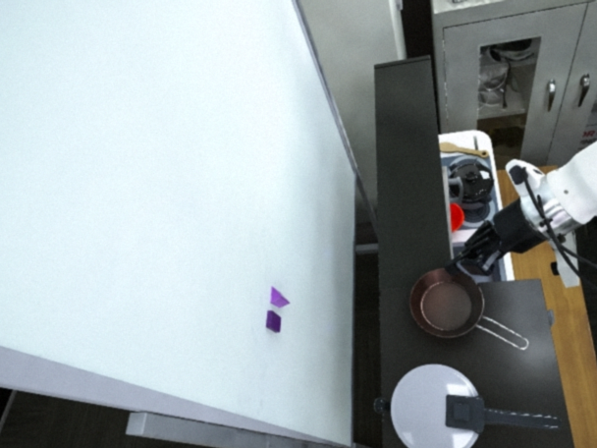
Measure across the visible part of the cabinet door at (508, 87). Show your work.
Real size ≈ 43.0 cm
Edge pixels: (446, 91), (565, 85)
Size in the image = √((565 − 446)² + (91 − 85)²) = 119 px
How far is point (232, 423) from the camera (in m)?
0.597
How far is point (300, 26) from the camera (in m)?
1.107
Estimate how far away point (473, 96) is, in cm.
171.9
